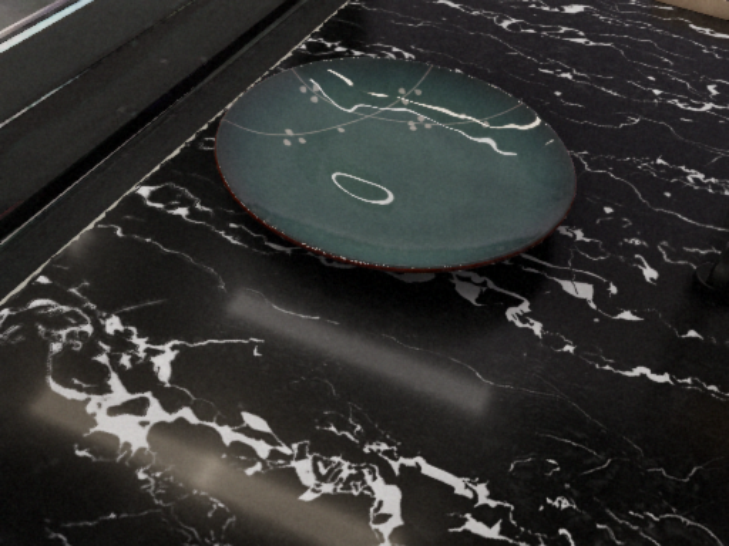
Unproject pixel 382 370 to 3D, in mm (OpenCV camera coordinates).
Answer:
(9, 47, 359)

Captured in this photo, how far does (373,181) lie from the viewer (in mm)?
449

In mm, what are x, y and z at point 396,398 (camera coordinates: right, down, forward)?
(15, 58, 348)

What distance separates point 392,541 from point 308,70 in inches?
12.60

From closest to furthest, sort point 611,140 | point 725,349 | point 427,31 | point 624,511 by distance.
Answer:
point 624,511 → point 725,349 → point 611,140 → point 427,31

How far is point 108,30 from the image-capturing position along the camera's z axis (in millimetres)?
555

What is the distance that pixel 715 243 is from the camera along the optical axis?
0.453m

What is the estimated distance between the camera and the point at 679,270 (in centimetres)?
43.2

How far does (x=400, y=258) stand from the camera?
1.278 feet

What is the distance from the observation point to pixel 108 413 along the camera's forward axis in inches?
12.89

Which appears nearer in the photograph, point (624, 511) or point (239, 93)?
point (624, 511)

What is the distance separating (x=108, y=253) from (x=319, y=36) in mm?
282

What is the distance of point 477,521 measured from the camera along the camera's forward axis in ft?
1.009

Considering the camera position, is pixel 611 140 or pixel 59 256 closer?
pixel 59 256

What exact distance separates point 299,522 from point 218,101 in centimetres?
32.9

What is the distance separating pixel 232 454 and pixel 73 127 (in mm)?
258

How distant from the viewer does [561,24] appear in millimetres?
651

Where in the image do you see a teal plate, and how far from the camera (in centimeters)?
[405, 204], 43.6 centimeters
